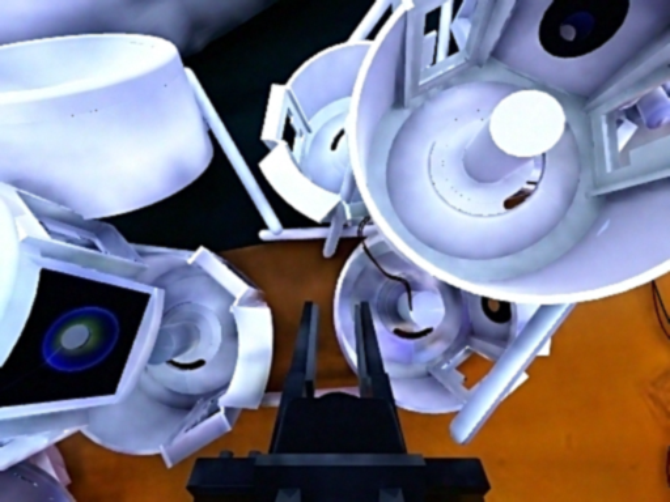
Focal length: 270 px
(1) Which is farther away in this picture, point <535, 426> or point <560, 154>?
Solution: Point <535, 426>
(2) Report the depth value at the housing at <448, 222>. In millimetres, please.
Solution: 109 millimetres
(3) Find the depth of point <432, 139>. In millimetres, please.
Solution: 108 millimetres
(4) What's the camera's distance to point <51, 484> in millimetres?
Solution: 133 millimetres
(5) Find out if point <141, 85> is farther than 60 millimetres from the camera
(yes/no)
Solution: Yes
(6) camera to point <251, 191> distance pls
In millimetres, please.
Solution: 151 millimetres
